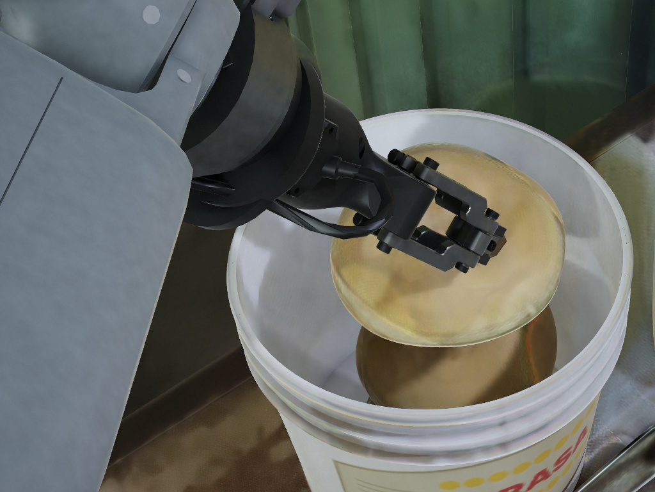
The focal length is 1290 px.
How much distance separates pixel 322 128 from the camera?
0.484m

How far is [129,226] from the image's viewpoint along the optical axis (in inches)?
11.95

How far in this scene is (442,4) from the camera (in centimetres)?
173.4

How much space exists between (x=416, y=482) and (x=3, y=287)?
0.443m

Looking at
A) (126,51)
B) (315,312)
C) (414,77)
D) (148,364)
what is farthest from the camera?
(148,364)

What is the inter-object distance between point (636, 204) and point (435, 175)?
1.401 feet

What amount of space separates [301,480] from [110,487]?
124 mm

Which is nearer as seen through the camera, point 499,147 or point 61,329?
point 61,329

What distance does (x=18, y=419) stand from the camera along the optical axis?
24.9 cm

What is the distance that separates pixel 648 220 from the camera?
3.018ft

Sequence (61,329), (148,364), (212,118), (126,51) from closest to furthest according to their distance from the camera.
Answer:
(61,329)
(126,51)
(212,118)
(148,364)

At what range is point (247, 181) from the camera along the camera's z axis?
0.485m

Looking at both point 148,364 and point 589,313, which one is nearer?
point 589,313

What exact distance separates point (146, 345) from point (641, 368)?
138.2 centimetres

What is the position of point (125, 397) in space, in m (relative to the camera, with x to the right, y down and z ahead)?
(-0.043, 0.032, 0.276)

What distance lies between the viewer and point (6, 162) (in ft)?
0.959

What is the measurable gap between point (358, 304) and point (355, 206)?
0.395 ft

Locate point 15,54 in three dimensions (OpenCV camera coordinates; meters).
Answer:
(-0.078, -0.047, 0.321)

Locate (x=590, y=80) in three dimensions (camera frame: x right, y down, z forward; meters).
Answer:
(0.313, -0.197, 1.540)

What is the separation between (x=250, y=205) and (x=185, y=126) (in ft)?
0.366

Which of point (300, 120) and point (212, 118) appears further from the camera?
point (300, 120)

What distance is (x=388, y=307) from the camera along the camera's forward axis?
25.24 inches

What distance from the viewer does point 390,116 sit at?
750mm
